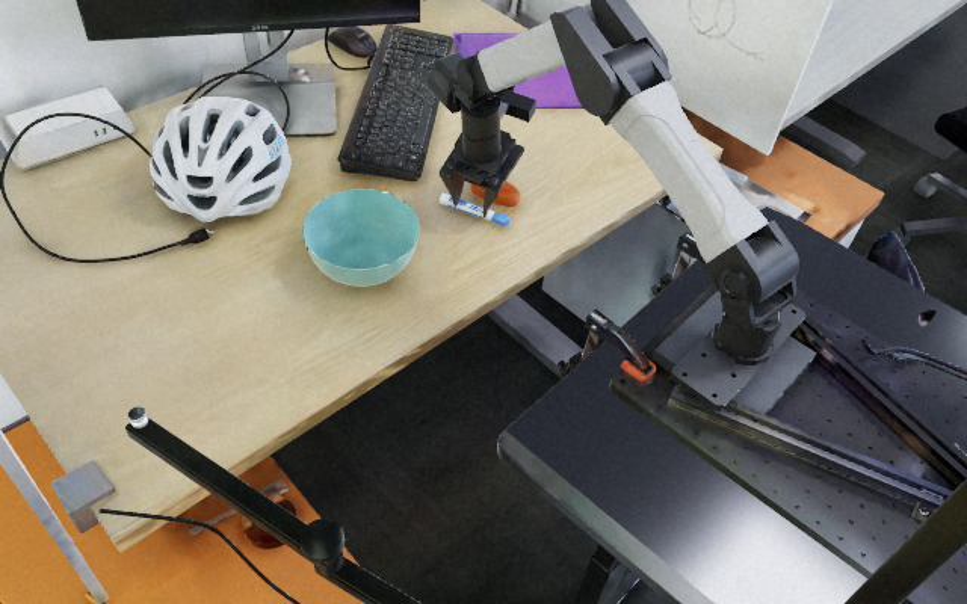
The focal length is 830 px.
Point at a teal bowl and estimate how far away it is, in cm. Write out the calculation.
Pixel: (355, 218)
Opposite edges: (304, 237), (418, 237)
Size in the image = 418 - 304 = 114 px
Real size: about 16.7 cm
Depth = focal length * real size / size in the image = 830 * 16.7 / 114 = 121.6 cm
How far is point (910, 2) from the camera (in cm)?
204.4
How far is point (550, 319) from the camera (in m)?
2.25
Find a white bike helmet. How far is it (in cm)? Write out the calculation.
Pixel: (231, 162)
Opposite edges: (149, 168), (286, 145)
Size in the image = sqrt((286 - 149)^2 + (168 - 145)^2) = 139 px
Real size: about 20.9 cm
Depth = focal length * real size / size in the image = 830 * 20.9 / 139 = 124.8 cm
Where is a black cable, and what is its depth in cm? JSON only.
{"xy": [201, 237], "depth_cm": 125.7}
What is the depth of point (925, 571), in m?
0.60
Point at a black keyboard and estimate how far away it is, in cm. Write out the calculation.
Pixel: (395, 85)
Opposite edges: (359, 95), (436, 113)
Size in the image = sqrt((436 - 359)^2 + (113 - 95)^2) = 79 px
Real size: about 14.2 cm
Depth = focal length * real size / size in the image = 830 * 14.2 / 79 = 149.2 cm
